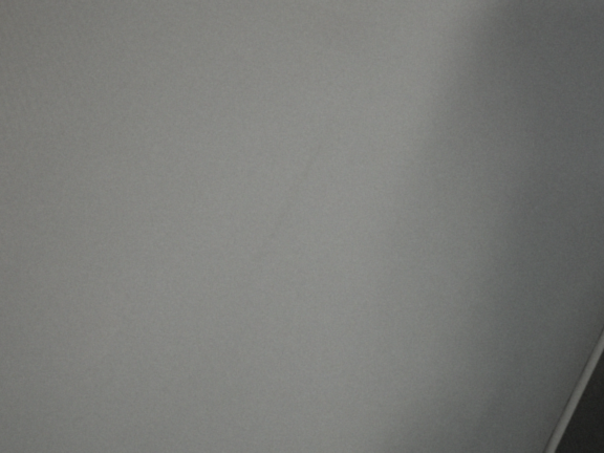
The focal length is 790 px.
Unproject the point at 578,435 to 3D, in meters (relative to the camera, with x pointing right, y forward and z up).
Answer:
(0.087, 0.244, -0.066)

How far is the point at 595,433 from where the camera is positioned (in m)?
0.24

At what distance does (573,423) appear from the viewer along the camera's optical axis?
0.809 ft

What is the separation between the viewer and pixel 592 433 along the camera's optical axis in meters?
0.24

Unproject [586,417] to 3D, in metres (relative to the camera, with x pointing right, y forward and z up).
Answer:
(0.090, 0.247, -0.061)

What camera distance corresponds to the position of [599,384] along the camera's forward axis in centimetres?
25.3

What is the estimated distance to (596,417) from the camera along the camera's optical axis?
0.25 metres

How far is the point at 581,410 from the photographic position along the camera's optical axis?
24.8cm

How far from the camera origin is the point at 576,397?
0.27 metres

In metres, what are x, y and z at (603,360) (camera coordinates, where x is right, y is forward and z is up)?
(0.100, 0.257, -0.044)

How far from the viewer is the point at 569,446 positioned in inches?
9.55

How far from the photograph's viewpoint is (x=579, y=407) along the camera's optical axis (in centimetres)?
24.9
